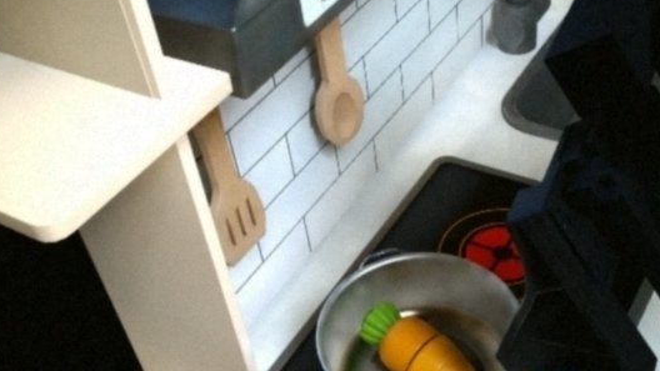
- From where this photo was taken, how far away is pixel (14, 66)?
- 13.9 in.
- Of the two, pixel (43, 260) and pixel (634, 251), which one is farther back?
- Pixel (43, 260).
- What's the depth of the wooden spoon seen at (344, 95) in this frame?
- 21.8 in.
